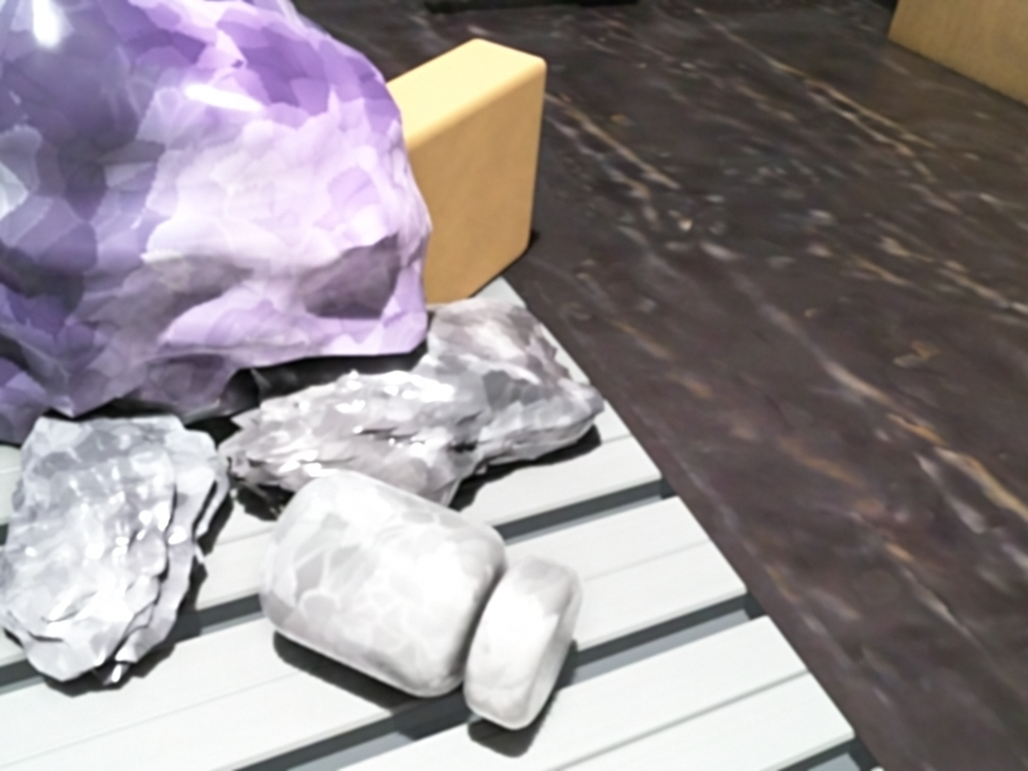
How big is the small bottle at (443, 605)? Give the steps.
True size ≈ 6.8 cm
Edge pixels: (269, 536), (566, 655)
Size in the image = √((566 - 269)² + (655 - 536)²) = 320 px
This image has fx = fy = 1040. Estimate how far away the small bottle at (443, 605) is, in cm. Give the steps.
Depth = focal length × true size / size in the image = 1040 × 6.8 / 320 = 22.1 cm
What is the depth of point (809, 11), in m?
0.625
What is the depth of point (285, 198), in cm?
24.4
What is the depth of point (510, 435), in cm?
28.1
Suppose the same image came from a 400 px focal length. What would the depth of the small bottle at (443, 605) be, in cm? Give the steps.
Depth = focal length × true size / size in the image = 400 × 6.8 / 320 = 8.5 cm
